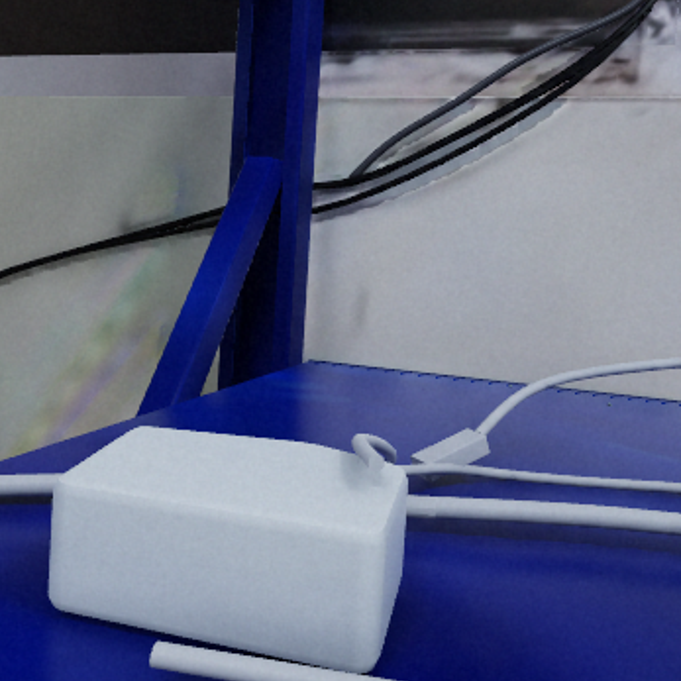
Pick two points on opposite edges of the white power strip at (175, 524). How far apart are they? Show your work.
True span: about 7.1 cm
Edge pixels: (53, 498), (402, 573)
Span in pixels = sqrt((402 - 53)^2 + (573 - 498)^2) = 357 px
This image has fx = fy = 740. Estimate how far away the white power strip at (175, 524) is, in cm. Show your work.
Depth = focal length * true span / span in pixels = 740 * 7.1 / 357 = 14.7 cm
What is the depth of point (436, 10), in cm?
50.2
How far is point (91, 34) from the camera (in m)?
0.582
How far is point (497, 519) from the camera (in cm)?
20.6
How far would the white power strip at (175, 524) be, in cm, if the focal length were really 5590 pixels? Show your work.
Depth = focal length * true span / span in pixels = 5590 * 7.1 / 357 = 111.2 cm
